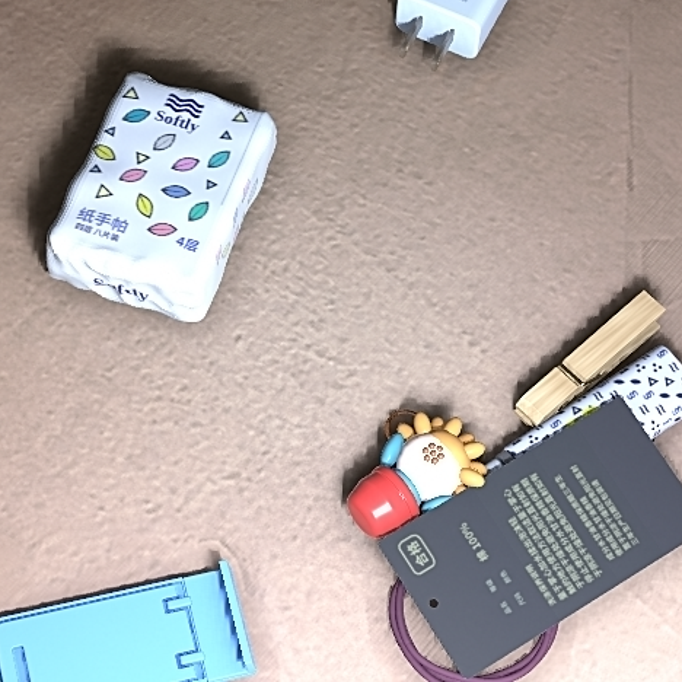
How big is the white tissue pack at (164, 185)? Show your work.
True size ≈ 8.1 cm
Edges: (115, 301), (205, 91)
Size in pixels = √((205 - 115)² + (301 - 91)²) = 228 px
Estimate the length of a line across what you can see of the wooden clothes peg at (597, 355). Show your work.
True size ≈ 6.4 cm
Edges: (523, 421), (658, 303)
Size in pixels = √((658 - 523)² + (421 - 303)²) = 179 px
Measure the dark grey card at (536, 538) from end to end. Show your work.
True size ≈ 9.7 cm
Edges: (421, 611), (664, 458)
Size in pixels = √((664 - 421)² + (611 - 458)²) = 287 px
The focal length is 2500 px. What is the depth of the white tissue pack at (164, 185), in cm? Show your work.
Distance = focal length × true size / size in pixels = 2500 × 8.1 / 228 = 88.8 cm
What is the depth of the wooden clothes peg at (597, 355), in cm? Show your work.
Distance = focal length × true size / size in pixels = 2500 × 6.4 / 179 = 89.4 cm
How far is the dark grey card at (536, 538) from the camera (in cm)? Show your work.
Distance = focal length × true size / size in pixels = 2500 × 9.7 / 287 = 84.5 cm
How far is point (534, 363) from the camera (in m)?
0.852
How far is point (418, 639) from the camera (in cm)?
79.9
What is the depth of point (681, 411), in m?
0.833
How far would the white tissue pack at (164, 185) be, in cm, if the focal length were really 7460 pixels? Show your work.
Distance = focal length × true size / size in pixels = 7460 × 8.1 / 228 = 265.0 cm
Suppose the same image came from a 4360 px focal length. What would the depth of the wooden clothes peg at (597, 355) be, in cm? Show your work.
Distance = focal length × true size / size in pixels = 4360 × 6.4 / 179 = 155.9 cm
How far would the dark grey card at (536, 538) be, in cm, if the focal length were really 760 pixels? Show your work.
Distance = focal length × true size / size in pixels = 760 × 9.7 / 287 = 25.7 cm
